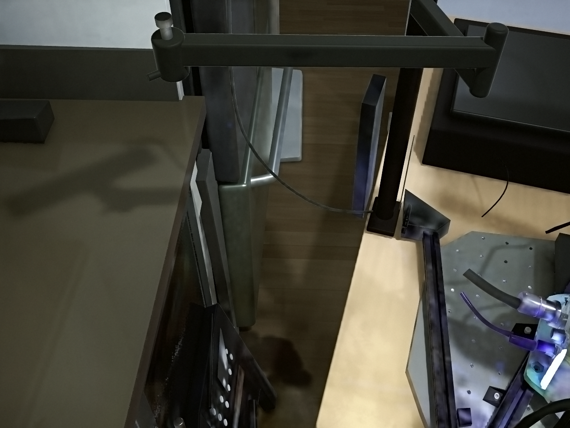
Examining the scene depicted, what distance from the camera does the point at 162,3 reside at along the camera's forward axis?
37.46 inches

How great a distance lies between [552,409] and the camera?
0.276 metres

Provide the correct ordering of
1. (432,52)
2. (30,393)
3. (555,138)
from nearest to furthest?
(432,52) → (30,393) → (555,138)

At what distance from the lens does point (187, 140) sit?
100.5 centimetres

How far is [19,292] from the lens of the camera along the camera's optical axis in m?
0.777

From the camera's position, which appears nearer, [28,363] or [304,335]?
[28,363]

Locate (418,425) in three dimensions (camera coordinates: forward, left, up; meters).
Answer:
(0.757, -0.177, -0.280)

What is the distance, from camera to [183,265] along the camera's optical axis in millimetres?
1100

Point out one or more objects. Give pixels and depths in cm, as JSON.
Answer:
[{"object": "dark rectangular block", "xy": [21, 125], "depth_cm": 96.7}]

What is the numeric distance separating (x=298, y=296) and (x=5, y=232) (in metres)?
1.157

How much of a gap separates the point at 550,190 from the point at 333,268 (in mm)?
982

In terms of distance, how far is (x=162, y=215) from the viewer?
877 mm

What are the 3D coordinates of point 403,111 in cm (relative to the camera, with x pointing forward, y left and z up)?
(82.5, -17.1, 14.8)

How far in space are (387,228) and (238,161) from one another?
419 millimetres

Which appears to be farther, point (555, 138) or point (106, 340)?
point (555, 138)

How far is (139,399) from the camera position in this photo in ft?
2.315

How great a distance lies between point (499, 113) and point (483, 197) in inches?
6.12

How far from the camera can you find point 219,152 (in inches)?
48.49
